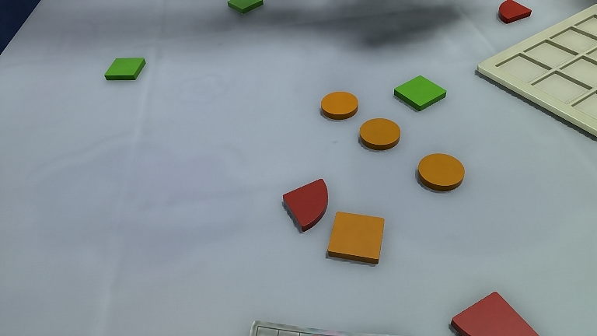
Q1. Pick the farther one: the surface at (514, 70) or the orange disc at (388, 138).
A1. The surface at (514, 70)

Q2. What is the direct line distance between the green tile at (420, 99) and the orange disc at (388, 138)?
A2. 4.5 centimetres

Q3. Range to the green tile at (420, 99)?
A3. 29.2 centimetres

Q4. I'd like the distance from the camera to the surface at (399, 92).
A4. 30.0 centimetres

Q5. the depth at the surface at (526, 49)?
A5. 32.2 centimetres

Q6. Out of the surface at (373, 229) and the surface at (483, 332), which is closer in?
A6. The surface at (483, 332)

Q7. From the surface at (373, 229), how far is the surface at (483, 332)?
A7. 6.8 centimetres

